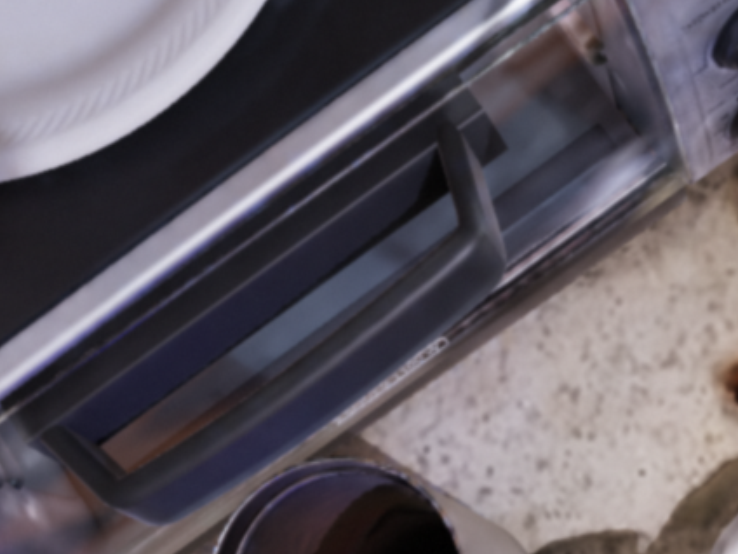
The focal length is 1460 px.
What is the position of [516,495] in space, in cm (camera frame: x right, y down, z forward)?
(6.2, 9.3, 61.8)

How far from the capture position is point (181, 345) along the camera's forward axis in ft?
1.49

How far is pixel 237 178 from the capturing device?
0.45 m

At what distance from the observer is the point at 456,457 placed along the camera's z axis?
628mm

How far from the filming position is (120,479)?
17.14 inches

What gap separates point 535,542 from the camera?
2.008 ft

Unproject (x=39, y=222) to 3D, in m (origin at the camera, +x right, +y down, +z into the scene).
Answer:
(-0.099, -0.016, 0.462)

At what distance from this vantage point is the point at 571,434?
2.026 ft

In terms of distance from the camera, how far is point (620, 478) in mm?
609

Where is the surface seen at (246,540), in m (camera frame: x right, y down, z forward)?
(-0.038, 0.082, 0.461)

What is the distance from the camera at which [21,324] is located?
45.7cm

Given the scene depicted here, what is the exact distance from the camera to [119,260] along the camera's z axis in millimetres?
454
